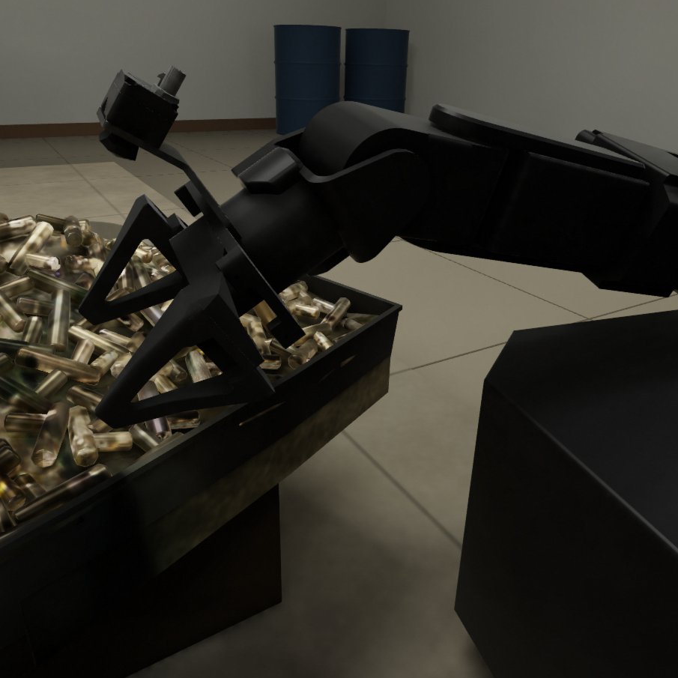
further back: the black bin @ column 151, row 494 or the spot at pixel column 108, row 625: spot at pixel column 108, row 625
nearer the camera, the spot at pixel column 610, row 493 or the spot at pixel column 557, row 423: spot at pixel column 610, row 493
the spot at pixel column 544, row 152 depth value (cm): 34.1
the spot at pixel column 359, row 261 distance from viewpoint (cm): 32.2
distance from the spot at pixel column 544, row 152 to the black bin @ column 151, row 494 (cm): 29.3
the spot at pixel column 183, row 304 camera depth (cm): 25.6
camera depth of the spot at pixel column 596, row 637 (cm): 31.1
